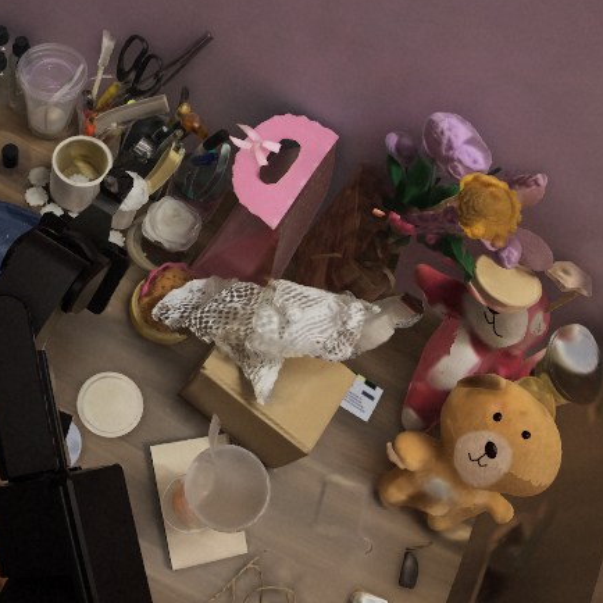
please estimate depth for the cream round lid at <121, 399>
It's roughly 30.3 in from the lens.
Is distance camera to the translucent cup at <234, 482> smaller than 12 in? (yes/no)
no
How far is the translucent cup at <234, 482> located from the white mesh at <356, 328>?
Close to 8.0 in.
how far apart the cream round lid at <121, 399> and the clear plastic cup at <59, 74>
Somewhere around 16.8 in.
What's the depth of point <121, 257> in this frame?
Looks like 25.0 in.
